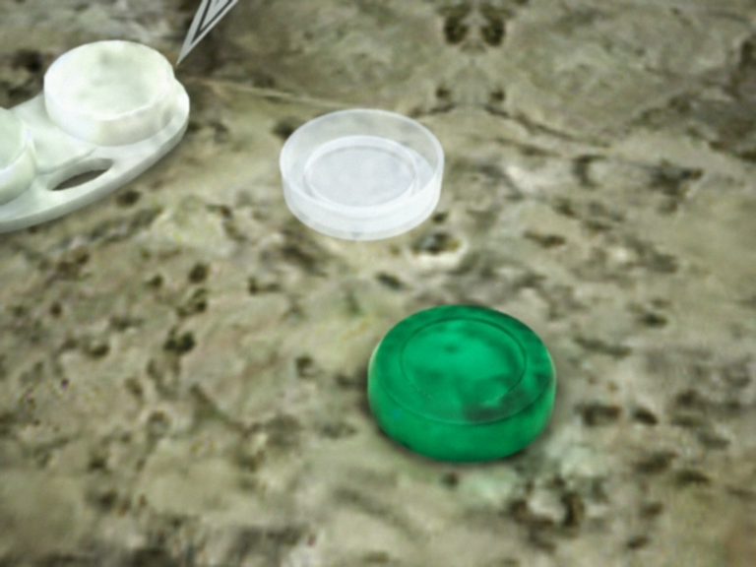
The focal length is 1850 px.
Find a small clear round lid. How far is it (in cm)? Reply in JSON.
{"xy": [328, 193], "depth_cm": 36.7}
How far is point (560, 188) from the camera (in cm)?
37.1
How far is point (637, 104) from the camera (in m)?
0.391
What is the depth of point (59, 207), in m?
0.362
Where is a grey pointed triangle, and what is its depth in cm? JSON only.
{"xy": [207, 16], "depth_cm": 39.8}
